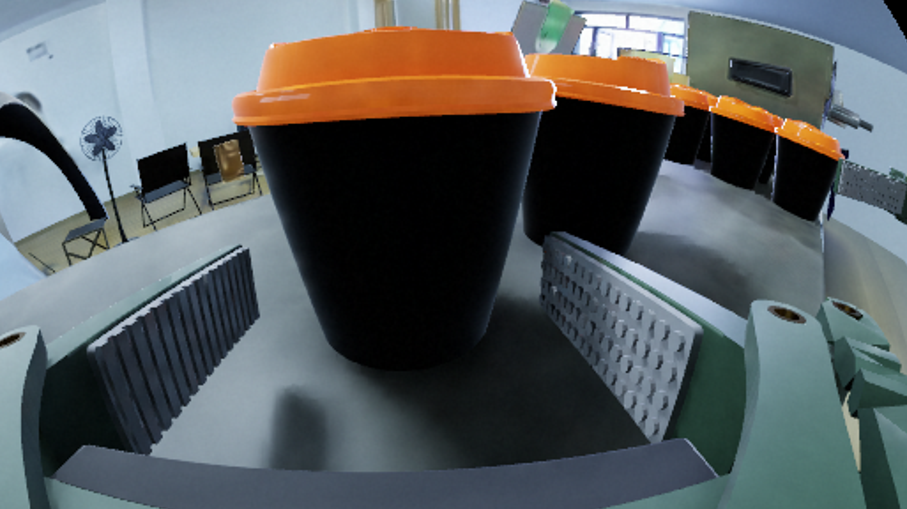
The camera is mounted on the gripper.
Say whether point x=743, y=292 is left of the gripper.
Nope
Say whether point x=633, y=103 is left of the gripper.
Nope
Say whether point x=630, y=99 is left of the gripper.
Nope
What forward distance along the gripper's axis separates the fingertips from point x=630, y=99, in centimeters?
Around 2.2 cm
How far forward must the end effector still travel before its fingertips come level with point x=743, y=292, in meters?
Around 0.025 m
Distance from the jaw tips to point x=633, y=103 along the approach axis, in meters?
Around 0.022 m
